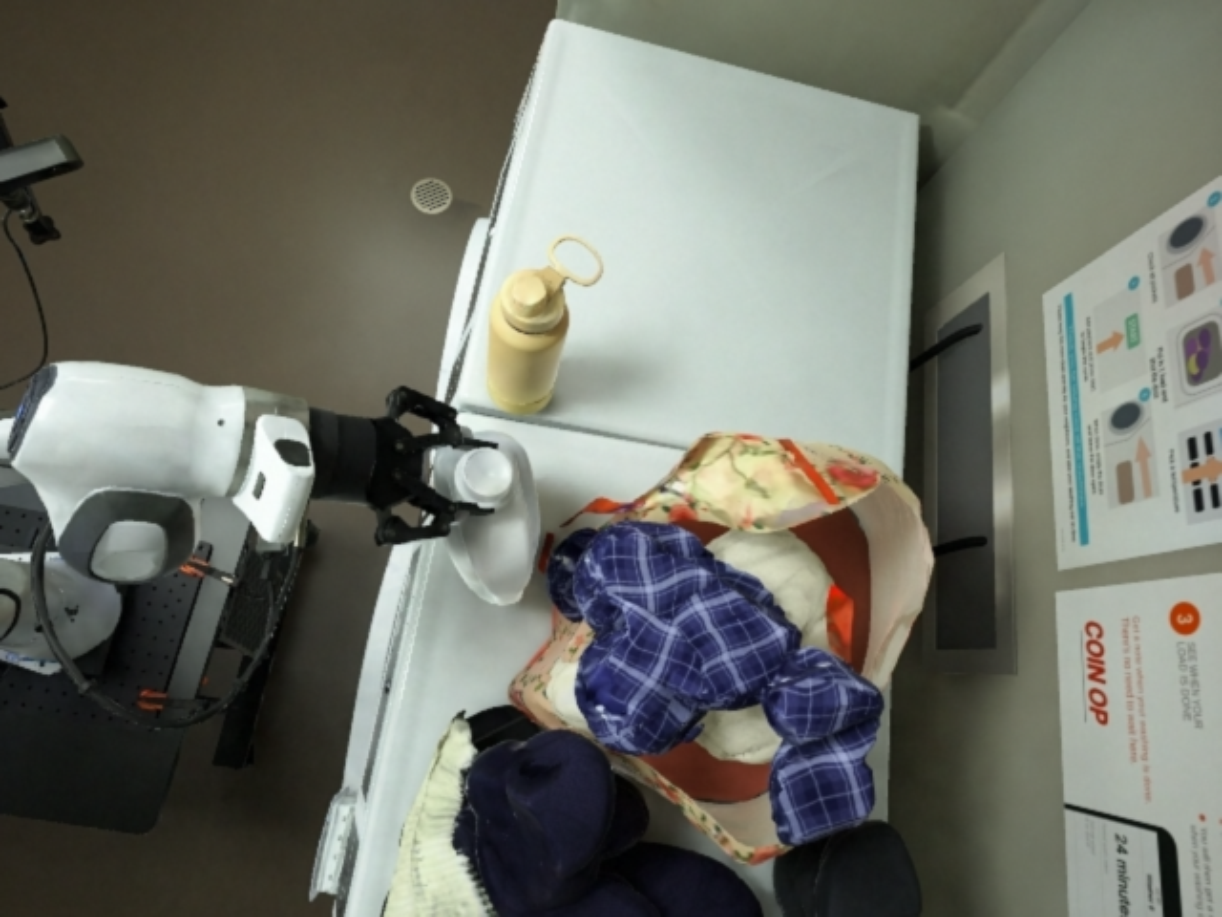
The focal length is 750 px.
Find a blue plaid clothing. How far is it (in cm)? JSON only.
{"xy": [724, 658], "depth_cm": 74.0}
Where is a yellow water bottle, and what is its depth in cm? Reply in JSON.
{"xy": [520, 384], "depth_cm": 92.5}
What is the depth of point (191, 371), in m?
2.10
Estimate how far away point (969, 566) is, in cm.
114.9
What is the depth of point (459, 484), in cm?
68.5
